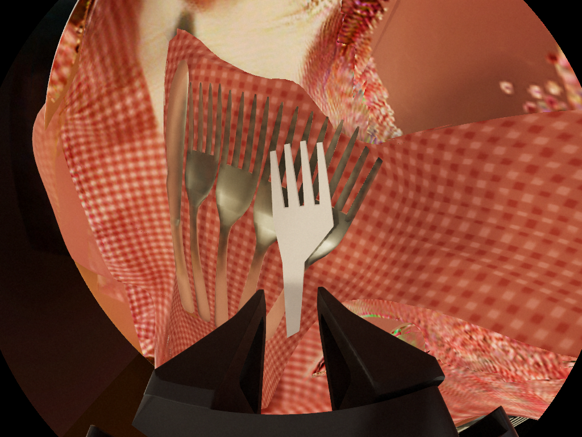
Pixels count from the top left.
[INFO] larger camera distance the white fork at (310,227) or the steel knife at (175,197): the steel knife
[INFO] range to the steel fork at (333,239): 10.4 cm
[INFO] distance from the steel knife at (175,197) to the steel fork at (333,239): 10.2 cm
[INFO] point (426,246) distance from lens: 7.1 cm
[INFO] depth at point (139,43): 6.3 cm
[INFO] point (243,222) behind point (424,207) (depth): 5.0 cm
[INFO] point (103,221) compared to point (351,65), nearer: point (351,65)
